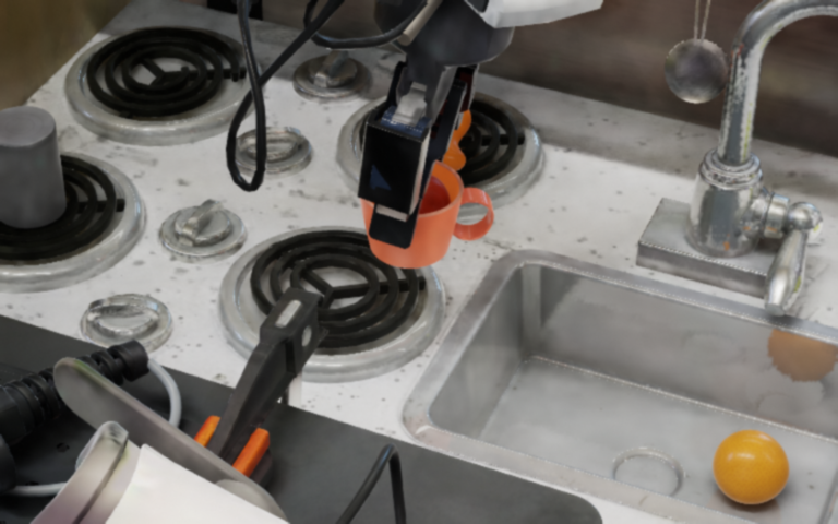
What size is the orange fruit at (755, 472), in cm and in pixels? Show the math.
Actual span: about 4.3 cm
Edges: (723, 440), (777, 494)
Span in pixels = sqrt((777 - 723)^2 + (494 - 440)^2) = 76 px
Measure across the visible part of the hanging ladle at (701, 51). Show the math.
Actual span: about 3.2 cm
Edges: (671, 51), (723, 51)
Span in pixels = 723 - 671 = 52 px
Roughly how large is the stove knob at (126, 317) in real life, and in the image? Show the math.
Actual span: about 4.2 cm
Edges: (87, 317), (160, 317)
Span in pixels = 160 - 87 = 73 px
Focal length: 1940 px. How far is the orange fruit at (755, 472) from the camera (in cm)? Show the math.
Distance from the camera = focal length * actual span / span in pixels = 1940 * 4.3 / 76 = 109.8 cm
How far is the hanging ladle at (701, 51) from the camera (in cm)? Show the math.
Distance from the camera = focal length * actual span / span in pixels = 1940 * 3.2 / 52 = 119.4 cm
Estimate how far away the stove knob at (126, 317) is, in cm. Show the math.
Distance from the camera = focal length * actual span / span in pixels = 1940 * 4.2 / 73 = 111.6 cm
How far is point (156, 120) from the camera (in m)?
1.29
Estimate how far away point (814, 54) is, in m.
1.24
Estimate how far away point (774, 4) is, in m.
1.08
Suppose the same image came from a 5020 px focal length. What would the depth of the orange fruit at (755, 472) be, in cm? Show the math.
Distance from the camera = focal length * actual span / span in pixels = 5020 * 4.3 / 76 = 284.0 cm
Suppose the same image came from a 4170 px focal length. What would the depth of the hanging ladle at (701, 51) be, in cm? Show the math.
Distance from the camera = focal length * actual span / span in pixels = 4170 * 3.2 / 52 = 256.6 cm
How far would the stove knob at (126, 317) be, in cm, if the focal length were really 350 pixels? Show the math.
Distance from the camera = focal length * actual span / span in pixels = 350 * 4.2 / 73 = 20.1 cm
